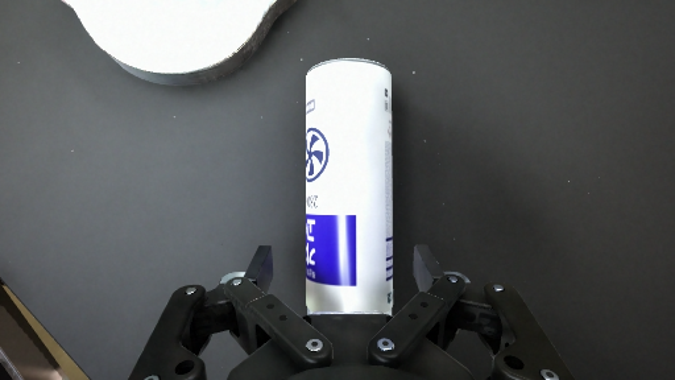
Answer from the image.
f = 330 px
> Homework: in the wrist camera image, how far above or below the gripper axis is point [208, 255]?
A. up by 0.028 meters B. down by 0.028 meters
B
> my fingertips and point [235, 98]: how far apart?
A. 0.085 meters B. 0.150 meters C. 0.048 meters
B
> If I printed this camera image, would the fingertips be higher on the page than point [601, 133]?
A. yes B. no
B
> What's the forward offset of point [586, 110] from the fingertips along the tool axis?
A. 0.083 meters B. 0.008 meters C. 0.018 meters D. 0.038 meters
A
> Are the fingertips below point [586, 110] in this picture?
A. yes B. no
A
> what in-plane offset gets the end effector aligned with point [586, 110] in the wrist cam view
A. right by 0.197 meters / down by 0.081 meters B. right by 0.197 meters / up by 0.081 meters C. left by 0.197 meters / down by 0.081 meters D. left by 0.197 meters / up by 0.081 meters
B
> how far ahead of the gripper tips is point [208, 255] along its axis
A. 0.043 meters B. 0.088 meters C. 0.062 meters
A
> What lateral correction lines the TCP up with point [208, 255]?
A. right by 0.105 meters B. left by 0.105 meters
B
